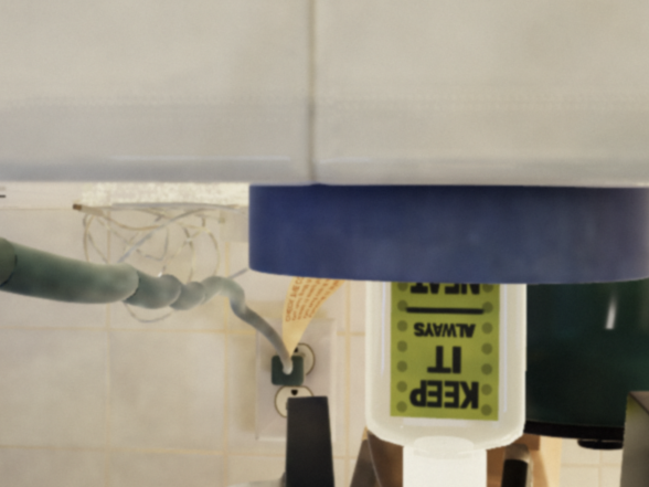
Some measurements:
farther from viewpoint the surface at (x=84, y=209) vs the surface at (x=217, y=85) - the surface at (x=84, y=209)
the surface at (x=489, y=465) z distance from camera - 61 centimetres
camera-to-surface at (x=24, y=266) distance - 13 centimetres
